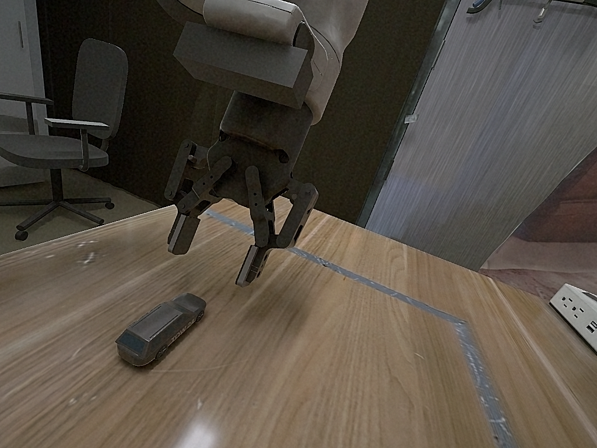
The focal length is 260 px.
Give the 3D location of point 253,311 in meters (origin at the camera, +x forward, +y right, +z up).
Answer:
(0.264, -0.045, -0.089)

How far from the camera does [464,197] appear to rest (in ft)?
5.04

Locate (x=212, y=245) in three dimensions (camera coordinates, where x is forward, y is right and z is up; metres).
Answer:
(0.353, -0.117, -0.029)

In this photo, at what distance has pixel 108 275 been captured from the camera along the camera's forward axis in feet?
0.84

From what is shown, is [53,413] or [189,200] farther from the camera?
[189,200]

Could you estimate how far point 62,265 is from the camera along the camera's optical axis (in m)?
0.25

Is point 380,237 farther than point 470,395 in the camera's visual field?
Yes

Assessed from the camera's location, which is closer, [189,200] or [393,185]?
[189,200]

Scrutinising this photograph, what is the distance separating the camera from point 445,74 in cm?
139.2

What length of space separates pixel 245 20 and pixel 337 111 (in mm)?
1540

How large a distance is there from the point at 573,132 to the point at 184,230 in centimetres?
188.4

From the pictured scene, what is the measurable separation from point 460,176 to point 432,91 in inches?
19.95

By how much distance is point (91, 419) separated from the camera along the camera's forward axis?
152 mm

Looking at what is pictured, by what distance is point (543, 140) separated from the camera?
1346 millimetres

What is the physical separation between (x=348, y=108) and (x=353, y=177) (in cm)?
40.5

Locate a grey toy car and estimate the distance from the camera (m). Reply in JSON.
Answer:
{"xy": [161, 319], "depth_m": 0.198}

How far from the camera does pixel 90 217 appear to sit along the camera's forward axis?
1.68m

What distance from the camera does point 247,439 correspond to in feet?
0.54
